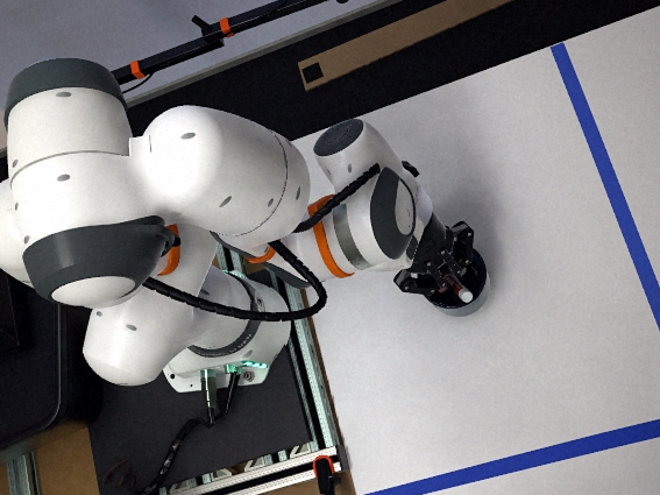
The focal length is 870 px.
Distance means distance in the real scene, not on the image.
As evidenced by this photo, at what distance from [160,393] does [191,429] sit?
87 mm

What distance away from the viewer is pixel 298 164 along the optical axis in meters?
0.82

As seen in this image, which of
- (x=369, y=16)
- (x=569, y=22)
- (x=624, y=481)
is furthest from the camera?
(x=369, y=16)

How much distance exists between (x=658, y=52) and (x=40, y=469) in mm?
1216

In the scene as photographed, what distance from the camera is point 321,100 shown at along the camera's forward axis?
7.644 ft

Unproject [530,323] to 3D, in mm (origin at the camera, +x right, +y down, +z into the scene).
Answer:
(301, 114, 1315)

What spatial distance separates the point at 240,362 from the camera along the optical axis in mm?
1290

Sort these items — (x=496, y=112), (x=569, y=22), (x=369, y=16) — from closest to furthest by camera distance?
(x=496, y=112)
(x=569, y=22)
(x=369, y=16)

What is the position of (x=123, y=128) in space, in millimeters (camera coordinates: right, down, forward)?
(-177, -102, 747)

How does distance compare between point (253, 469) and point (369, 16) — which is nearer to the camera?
point (253, 469)

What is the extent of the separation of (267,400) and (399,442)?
21.1 centimetres

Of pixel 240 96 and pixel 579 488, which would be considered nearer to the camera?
pixel 579 488

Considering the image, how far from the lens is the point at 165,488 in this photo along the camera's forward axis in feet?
4.48

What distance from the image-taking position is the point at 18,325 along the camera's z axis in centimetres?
125.2

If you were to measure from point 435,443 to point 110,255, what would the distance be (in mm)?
758

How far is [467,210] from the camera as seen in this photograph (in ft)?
4.54

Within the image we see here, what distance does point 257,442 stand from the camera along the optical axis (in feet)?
4.33

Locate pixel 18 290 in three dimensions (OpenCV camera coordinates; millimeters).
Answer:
(-461, 64, 1282)

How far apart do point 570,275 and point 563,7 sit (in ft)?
3.71

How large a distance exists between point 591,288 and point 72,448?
0.88 meters

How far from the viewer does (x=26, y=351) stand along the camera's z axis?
4.196 feet

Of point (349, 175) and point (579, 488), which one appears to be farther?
point (579, 488)

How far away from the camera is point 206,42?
4.614ft
